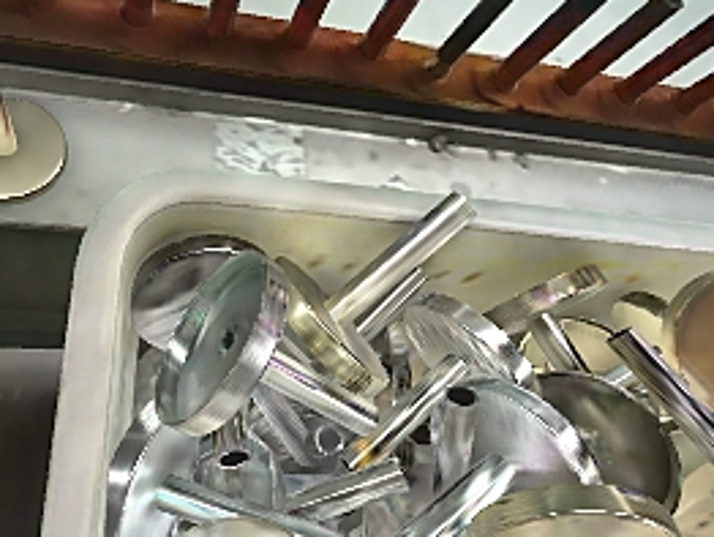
Work out how far the white plastic bin @ (74, 535) is from the camera's viewpoint. -> About 14.2 cm
The spot at pixel (9, 323) is how far from the camera? -> About 46.1 cm
Which object lies further away from the lens, the spot at pixel (28, 203) or the spot at pixel (690, 94)? -> The spot at pixel (690, 94)
Could you estimate how far the spot at pixel (34, 72) is from the camera? -> About 26.4 cm
How far does the spot at pixel (709, 513) lie from the point of view of this shot? -> About 24.9 cm
Checking: how far is the spot at pixel (579, 276) from the white plastic bin @ (74, 535)? -> About 20.9 cm
What's the as-the-crow-flies distance from the spot at pixel (28, 203) to the spot at pixel (451, 66)? -> About 27.8 cm
the depth at the spot at pixel (579, 276)? -> About 25.0 cm
